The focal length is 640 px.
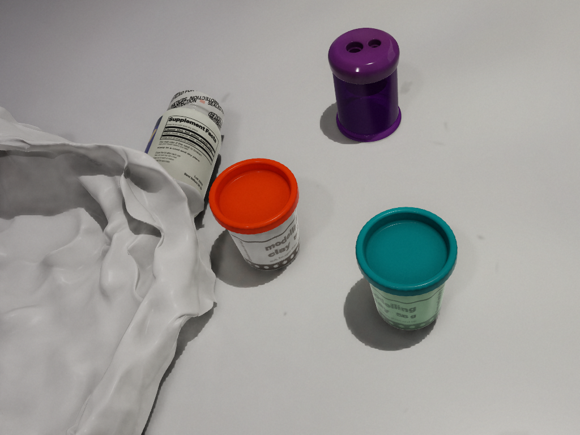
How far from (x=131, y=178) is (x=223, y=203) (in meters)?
0.061

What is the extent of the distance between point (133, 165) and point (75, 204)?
78 mm

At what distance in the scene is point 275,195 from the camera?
36.4 centimetres

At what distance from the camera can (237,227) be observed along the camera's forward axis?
13.64 inches

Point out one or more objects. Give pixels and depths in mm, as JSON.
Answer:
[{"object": "purple container", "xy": [379, 115], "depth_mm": 428}]

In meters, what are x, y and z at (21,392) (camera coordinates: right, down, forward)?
(-0.152, 0.100, 0.363)

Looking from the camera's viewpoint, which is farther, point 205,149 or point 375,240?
point 205,149

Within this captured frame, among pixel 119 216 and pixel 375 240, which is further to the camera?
pixel 119 216

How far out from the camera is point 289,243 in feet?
1.240

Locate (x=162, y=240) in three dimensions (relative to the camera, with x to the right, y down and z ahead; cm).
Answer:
(-7.5, 1.4, 37.8)

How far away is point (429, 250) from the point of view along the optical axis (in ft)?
1.067

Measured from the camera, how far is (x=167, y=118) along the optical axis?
423 millimetres

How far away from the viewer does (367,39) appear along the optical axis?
40.9 cm

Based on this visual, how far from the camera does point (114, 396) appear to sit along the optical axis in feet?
1.034

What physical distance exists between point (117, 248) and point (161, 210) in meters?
0.034

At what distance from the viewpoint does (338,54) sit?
0.404 m

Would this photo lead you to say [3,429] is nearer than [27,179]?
Yes

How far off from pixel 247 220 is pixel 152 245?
0.067 meters
